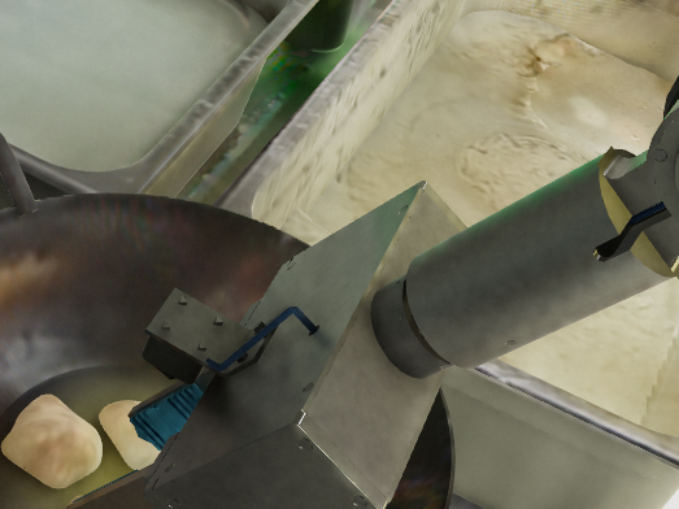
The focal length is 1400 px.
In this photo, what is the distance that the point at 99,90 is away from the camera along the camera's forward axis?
93.5cm

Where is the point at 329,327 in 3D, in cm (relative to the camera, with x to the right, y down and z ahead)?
(-0.4, 2.6, 49.1)

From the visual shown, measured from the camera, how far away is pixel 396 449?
47.2 cm

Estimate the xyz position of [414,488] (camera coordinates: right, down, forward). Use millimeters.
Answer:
(34, 108, 652)

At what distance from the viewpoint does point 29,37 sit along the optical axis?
0.961 meters

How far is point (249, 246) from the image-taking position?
0.740 meters

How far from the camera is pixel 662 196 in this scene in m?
0.428

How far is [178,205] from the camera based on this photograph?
2.418 feet

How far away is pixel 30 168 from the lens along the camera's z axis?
2.608ft

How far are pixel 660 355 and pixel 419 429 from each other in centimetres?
49.0

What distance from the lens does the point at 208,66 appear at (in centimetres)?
98.3

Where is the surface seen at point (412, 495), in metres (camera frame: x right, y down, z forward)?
(0.033, 0.111, 0.650)

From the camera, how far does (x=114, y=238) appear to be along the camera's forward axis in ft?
2.407
